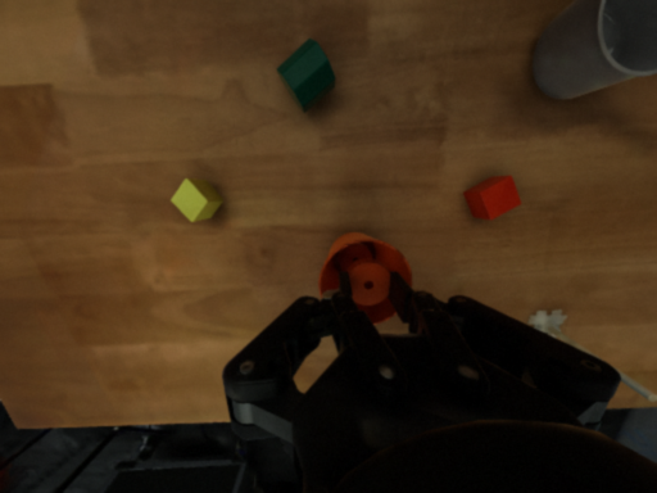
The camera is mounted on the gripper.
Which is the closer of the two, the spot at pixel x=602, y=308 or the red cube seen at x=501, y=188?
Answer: Closer: the red cube seen at x=501, y=188
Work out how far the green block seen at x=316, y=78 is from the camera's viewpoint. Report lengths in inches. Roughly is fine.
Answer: It's about 7 in away.
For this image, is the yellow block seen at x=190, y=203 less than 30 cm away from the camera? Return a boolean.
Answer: true
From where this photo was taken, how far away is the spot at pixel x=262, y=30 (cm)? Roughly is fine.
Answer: The depth is 20 cm.
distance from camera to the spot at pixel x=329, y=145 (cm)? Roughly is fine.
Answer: The depth is 22 cm.
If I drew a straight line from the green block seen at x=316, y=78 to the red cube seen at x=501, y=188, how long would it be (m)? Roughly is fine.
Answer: Just about 0.20 m.
